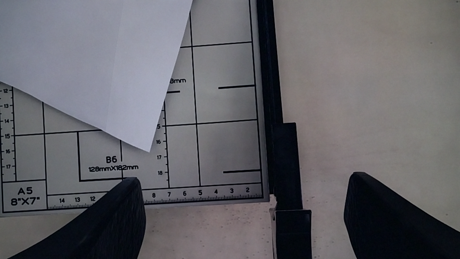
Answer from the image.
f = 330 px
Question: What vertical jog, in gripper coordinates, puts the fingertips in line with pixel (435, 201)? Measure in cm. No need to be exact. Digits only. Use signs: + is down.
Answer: 7

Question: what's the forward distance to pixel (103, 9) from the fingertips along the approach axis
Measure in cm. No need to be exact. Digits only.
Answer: 12

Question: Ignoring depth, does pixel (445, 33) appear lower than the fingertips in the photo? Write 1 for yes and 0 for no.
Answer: 0

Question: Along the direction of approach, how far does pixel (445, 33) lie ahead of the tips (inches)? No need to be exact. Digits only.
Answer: 6

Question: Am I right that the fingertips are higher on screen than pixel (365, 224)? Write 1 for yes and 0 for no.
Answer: 1

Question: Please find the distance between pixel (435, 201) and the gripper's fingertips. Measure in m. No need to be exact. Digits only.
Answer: 0.18

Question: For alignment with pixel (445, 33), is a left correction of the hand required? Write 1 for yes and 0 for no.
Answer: 0

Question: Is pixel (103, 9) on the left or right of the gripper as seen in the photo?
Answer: left

